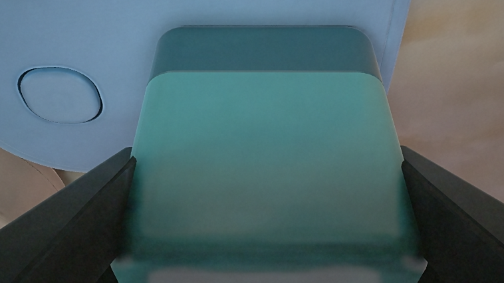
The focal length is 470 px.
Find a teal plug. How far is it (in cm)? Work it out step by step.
Location: (265, 203)
Endpoints: (133, 177), (404, 177)
Size in pixels = 404 − 133 = 271 px
Physical size ≈ 3.7 cm
Depth = focal length × physical size / size in pixels = 470 × 3.7 / 271 = 6.4 cm
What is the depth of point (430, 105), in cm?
14.9
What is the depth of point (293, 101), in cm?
7.3
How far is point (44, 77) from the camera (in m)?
0.097
